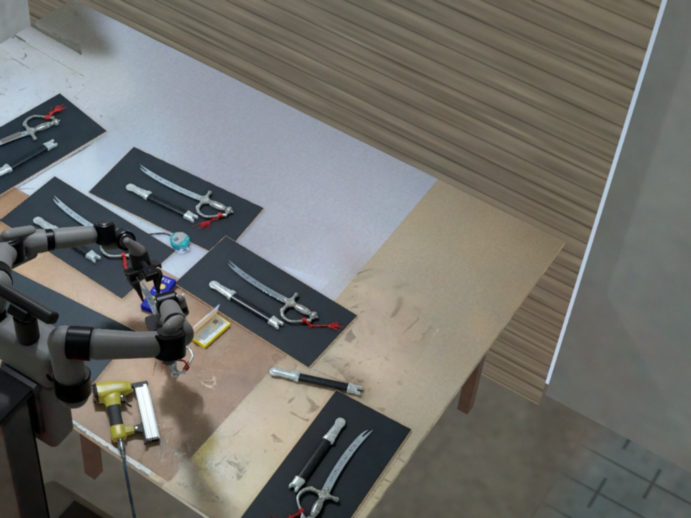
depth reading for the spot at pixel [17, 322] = 3.49 m.
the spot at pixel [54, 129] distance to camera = 4.72 m.
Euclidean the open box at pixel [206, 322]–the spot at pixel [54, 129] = 1.00 m.
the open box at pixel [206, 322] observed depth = 4.21 m.
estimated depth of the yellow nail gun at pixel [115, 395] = 3.98 m.
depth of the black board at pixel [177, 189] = 4.56 m.
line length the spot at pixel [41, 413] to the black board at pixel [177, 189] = 1.10 m.
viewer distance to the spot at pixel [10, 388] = 3.61 m.
